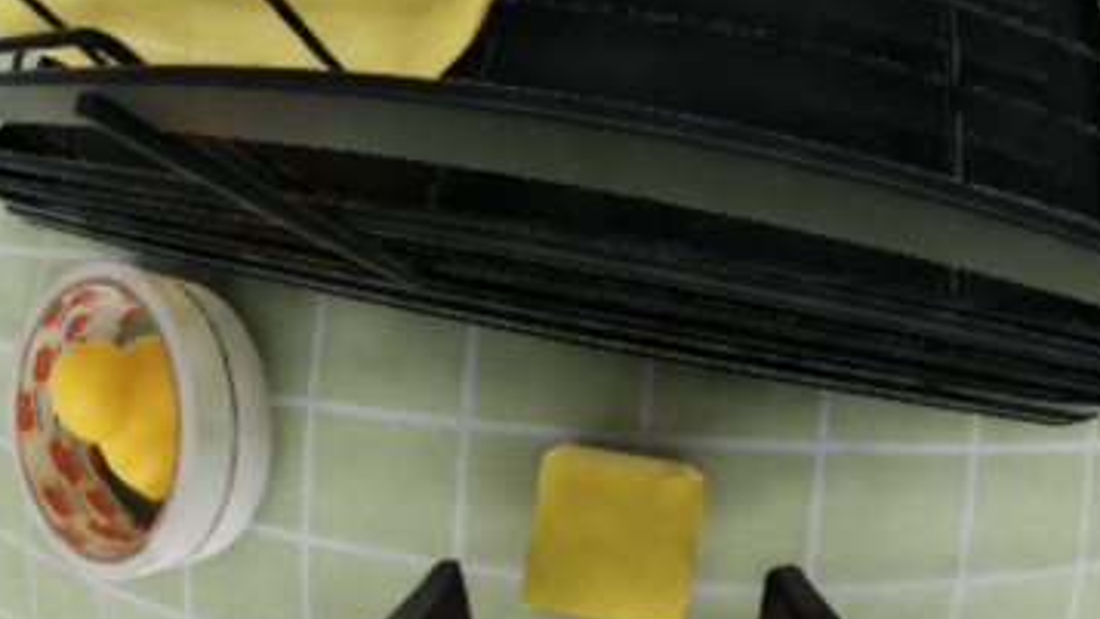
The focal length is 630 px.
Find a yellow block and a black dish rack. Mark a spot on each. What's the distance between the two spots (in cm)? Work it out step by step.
Yellow block: at (614, 562), depth ≈ 12.2 cm
Black dish rack: at (670, 158), depth ≈ 3.9 cm
Difference across the image ≈ 6.2 cm
Depth difference = 12.2 - 3.9 = 8.3 cm
Straight-line distance = √(difference across the image² + depth difference²) = √(6.2² + 8.3²) = 10.4 cm
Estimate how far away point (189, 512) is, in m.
0.125
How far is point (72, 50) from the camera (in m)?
0.131
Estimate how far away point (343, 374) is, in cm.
16.3
